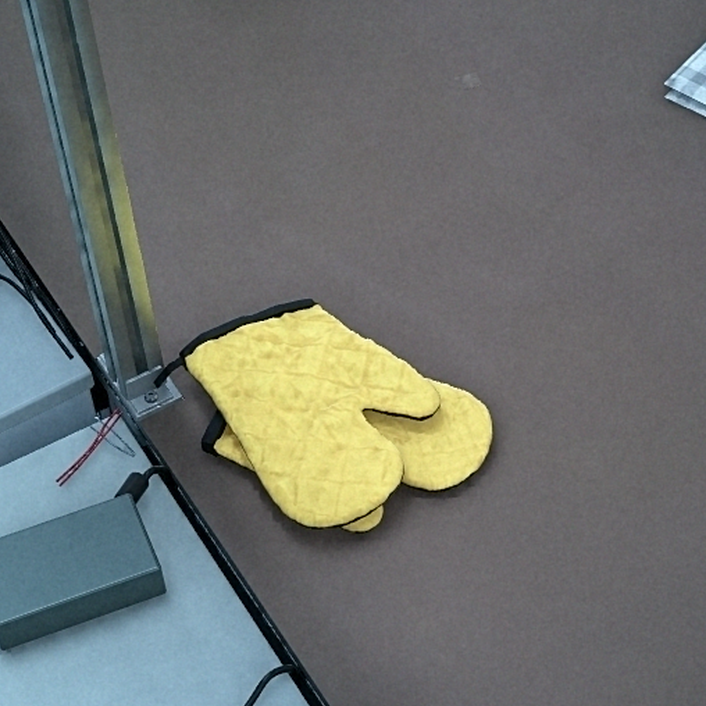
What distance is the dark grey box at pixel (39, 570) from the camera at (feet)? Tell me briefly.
6.3 feet.
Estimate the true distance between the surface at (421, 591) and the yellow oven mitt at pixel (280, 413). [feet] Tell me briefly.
Somewhere around 0.6 feet.
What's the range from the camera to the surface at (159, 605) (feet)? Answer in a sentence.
Its depth is about 6.3 feet.
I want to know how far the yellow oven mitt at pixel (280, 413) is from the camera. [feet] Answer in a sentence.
It's 6.5 feet away.
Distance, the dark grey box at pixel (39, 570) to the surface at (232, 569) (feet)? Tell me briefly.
Around 0.5 feet, point to point.
